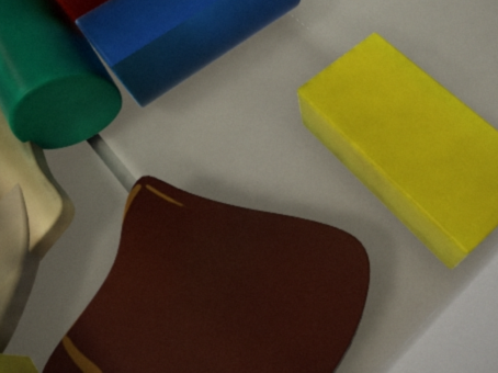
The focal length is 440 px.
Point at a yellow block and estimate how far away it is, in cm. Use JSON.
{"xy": [448, 154], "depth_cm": 10.6}
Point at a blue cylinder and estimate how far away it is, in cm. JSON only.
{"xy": [135, 30], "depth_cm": 11.6}
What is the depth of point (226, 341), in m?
0.095
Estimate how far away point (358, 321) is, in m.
0.095
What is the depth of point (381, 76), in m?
0.116
